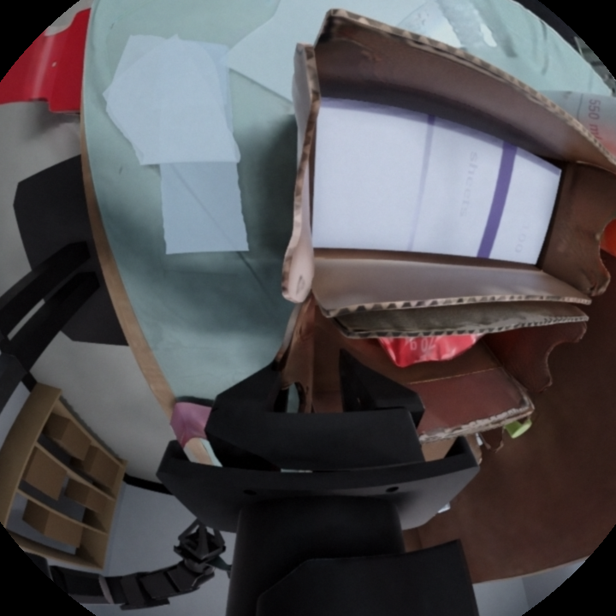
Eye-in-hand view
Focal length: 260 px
Operator: Measure the straight-line distance from point (x=101, y=148) to point (x=125, y=139). Measure in meters.
Robot: 0.038
Operator: How far back is the thin flat sheets @ (x=168, y=108) relative to point (x=212, y=469), as seen by the camera in meters?
Robot: 0.096
Operator: Determine the distance from the thin flat sheets @ (x=168, y=108) to the brown cardboard box @ (x=414, y=70). Measure in meters.
Robot: 0.205
